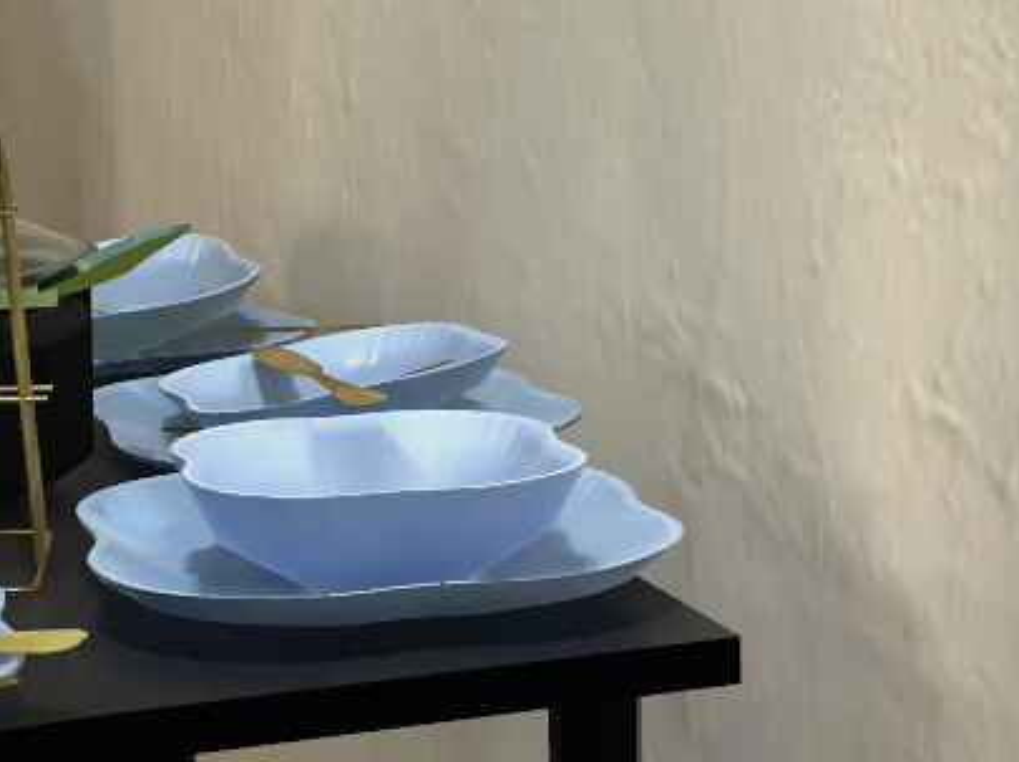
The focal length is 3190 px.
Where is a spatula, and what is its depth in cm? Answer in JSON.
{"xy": [91, 267], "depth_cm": 150.4}
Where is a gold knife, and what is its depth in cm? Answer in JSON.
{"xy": [76, 637], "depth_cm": 118.2}
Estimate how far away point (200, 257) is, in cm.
201.1
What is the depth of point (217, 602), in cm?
125.8
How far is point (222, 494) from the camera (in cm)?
130.0
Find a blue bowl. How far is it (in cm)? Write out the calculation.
Pixel: (476, 479)
Edge pixels: (201, 513), (573, 488)
Size in pixels = sqrt((573 - 201)^2 + (513 - 488)^2) = 373 px
Physical size ≈ 15.4 cm
Distance from the camera = focal length * physical size / size in pixels = 3190 * 15.4 / 373 = 131.7 cm
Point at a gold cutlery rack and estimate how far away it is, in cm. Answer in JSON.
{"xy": [3, 187], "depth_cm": 138.4}
